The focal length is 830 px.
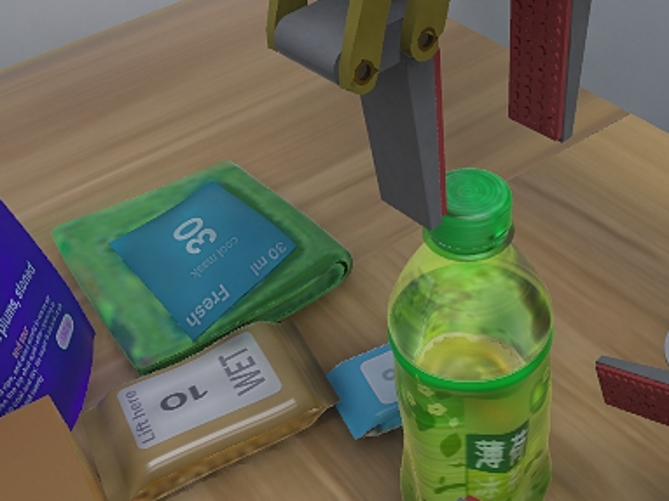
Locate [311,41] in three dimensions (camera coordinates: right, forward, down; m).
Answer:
(-0.005, 0.199, -0.049)

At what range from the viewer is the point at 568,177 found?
23.40 inches

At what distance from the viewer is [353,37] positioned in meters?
0.187

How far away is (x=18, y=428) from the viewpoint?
1.269 feet

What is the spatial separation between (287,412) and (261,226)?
0.484 ft

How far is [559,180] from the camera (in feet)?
1.944

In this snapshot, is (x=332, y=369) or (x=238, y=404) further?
(x=332, y=369)

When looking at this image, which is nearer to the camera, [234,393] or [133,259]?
[234,393]

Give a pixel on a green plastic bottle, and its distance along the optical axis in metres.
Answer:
(495, 315), 0.287 metres

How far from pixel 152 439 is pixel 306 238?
16.8 centimetres

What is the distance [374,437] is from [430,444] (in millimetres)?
123

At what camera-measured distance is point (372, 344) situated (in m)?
0.499

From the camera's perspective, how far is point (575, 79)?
0.849ft

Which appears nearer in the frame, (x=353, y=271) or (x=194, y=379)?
(x=194, y=379)

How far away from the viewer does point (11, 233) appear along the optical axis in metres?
0.467

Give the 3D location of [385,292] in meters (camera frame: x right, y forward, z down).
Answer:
(0.033, 0.531, 0.027)

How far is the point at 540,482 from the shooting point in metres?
0.378

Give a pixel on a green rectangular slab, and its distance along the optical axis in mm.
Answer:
(152, 337), 492 mm

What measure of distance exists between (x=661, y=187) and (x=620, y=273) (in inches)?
3.68

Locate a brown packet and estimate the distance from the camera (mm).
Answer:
[222, 425], 430 mm
